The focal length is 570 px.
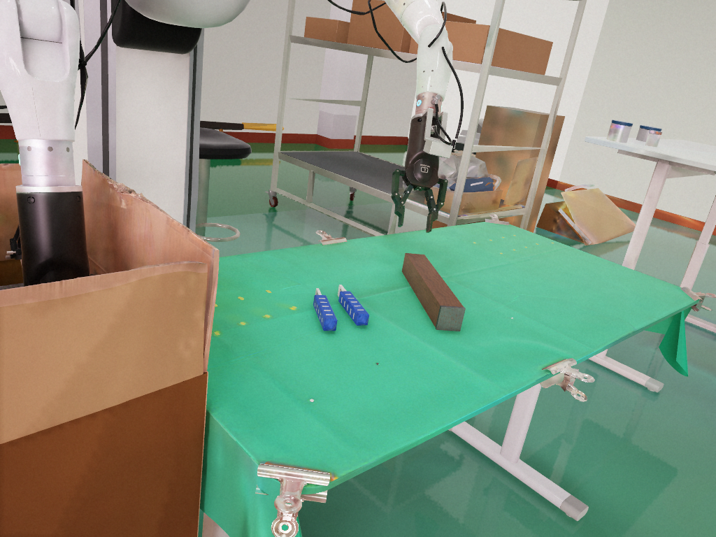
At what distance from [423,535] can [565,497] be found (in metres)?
0.44

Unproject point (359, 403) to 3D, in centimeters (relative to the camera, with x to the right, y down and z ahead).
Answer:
(0.2, 17.1, 72.0)

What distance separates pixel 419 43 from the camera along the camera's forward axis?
4.122 feet

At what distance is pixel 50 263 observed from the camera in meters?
0.67

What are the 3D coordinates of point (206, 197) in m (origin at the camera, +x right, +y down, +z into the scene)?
(-0.682, -0.320, 2.555)

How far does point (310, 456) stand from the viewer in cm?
61.3

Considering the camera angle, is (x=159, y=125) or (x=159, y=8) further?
(x=159, y=125)

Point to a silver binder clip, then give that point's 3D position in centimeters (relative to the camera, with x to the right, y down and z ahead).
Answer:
(286, 475), at (-7.3, 21.0, 57.4)

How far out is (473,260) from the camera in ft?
4.36

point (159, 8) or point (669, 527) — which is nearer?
point (159, 8)

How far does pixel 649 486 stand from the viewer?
1723 millimetres

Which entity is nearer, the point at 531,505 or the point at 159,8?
the point at 159,8

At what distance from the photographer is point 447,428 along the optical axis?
705 mm

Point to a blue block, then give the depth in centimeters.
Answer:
(356, 308), 93.1 centimeters

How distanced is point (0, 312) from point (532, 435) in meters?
1.75

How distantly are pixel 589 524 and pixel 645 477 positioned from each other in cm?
34.7

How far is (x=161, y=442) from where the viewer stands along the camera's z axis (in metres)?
0.61

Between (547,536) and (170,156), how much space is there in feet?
4.51

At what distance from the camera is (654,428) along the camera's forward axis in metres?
2.03
